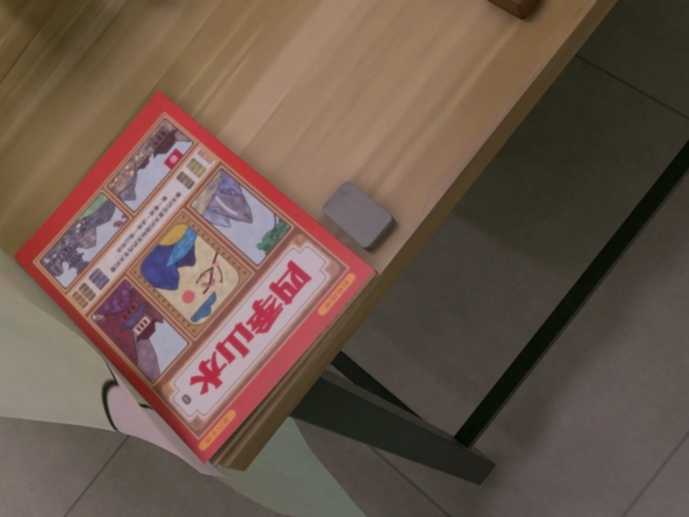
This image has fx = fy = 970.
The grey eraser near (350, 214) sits 56.8 cm from the camera.
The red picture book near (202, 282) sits 59.0 cm from the camera.
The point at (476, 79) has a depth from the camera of 57.7 cm.
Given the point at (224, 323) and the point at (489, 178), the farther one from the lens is the point at (489, 178).
